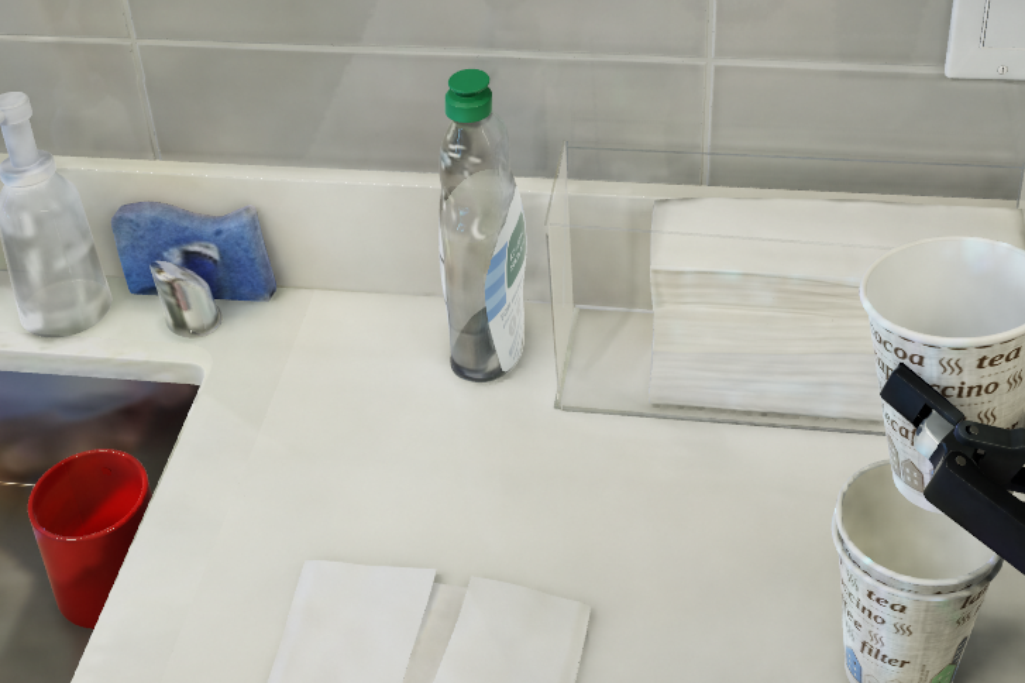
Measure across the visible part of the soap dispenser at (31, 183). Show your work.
True size ≈ 19.0 cm
Edges: (6, 93), (73, 334)
Size in pixels = √((73 - 6)² + (334 - 93)²) = 250 px
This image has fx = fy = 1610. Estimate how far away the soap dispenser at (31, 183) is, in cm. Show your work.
Distance = focal length × true size / size in pixels = 1610 × 19.0 / 250 = 122.4 cm
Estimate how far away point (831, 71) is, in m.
1.059
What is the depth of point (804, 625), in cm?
94.9
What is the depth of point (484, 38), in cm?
108.7
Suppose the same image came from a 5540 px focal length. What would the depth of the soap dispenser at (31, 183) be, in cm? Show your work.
Distance = focal length × true size / size in pixels = 5540 × 19.0 / 250 = 421.0 cm
